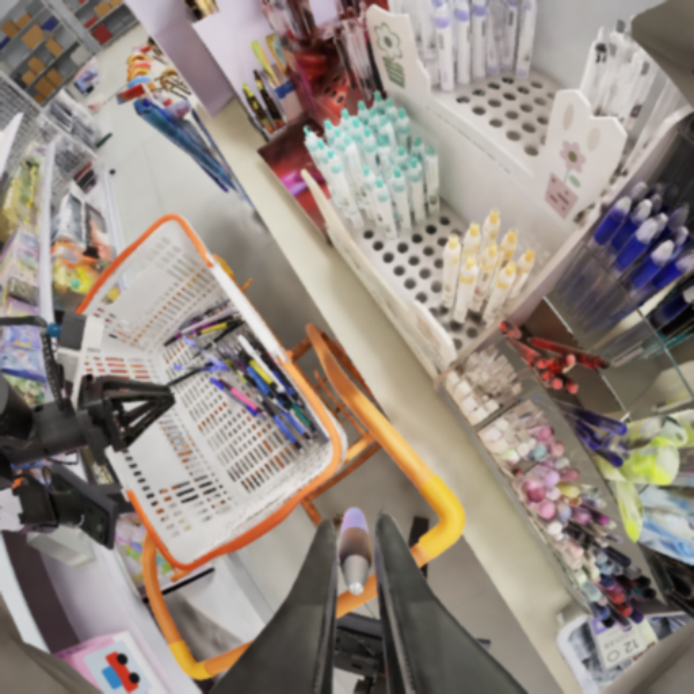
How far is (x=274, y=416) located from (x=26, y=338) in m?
0.99

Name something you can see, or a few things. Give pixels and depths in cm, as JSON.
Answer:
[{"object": "white basket", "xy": [214, 530], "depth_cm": 52.4}, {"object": "teal topped pen", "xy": [343, 187], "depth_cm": 32.9}, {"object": "yellow topped pen", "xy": [469, 248], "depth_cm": 25.7}, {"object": "orange cart", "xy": [408, 458], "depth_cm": 33.8}, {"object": "white pen", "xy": [614, 98], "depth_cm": 13.2}]

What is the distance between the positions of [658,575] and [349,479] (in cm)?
107.7

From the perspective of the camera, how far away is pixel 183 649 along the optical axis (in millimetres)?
328

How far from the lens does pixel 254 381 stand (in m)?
0.66

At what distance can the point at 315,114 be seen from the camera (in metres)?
0.50

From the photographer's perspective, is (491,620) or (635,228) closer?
(635,228)

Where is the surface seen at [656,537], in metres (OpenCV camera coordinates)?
(0.228, 0.140, 0.168)

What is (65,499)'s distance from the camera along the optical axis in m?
0.46

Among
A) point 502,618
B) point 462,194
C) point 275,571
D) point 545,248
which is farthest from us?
point 275,571

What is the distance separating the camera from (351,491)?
1.17m

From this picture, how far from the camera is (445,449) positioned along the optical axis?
0.41m

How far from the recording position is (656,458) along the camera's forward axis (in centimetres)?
16.1

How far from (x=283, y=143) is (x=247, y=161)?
103mm

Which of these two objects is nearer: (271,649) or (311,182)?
(271,649)

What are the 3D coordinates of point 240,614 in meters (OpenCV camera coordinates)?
(-0.387, 0.973, 1.013)

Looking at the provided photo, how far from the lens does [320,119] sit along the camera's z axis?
19.82 inches

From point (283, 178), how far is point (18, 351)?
104.9cm
